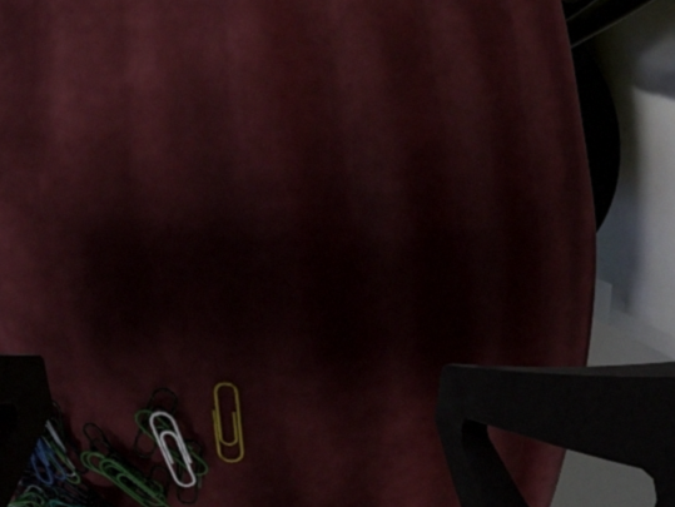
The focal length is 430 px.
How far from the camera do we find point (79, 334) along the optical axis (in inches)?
4.29

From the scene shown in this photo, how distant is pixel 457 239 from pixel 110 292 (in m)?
0.10

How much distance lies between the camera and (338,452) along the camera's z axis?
124 mm

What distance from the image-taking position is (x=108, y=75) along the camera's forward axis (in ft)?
0.32

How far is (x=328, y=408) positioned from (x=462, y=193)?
7.3cm

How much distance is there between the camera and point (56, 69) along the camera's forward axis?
94mm

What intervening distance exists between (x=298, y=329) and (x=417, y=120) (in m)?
0.07

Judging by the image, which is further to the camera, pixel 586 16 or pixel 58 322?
pixel 586 16

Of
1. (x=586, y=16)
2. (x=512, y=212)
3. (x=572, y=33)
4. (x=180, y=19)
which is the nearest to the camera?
(x=180, y=19)

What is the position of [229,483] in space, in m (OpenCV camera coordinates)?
(-0.033, 0.076, 0.122)

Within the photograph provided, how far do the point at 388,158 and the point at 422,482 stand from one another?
10.7 centimetres

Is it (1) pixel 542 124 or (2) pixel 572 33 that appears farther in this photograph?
(2) pixel 572 33

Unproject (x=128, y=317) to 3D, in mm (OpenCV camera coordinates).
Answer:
(-58, 19, 109)

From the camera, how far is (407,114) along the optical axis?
10.8 centimetres

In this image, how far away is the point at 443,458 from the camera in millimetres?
132

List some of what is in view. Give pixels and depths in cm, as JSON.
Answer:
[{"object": "green paper clip", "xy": [129, 491], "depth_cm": 10.7}, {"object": "yellow paper clip", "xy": [234, 421], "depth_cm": 11.5}]

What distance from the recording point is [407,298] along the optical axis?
0.12m

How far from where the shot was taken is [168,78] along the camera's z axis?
0.10 metres
